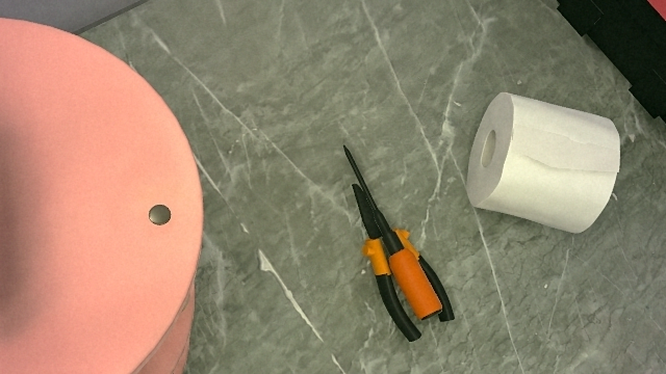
The white paper towel roll at (x=556, y=154) appears at a camera distance of 0.66 m.
From the camera's viewpoint, the farther of the long nosed pliers at (x=380, y=272) and the surface at (x=74, y=143) is the long nosed pliers at (x=380, y=272).
Measured from the camera, the surface at (x=476, y=219) is 0.74 m away.
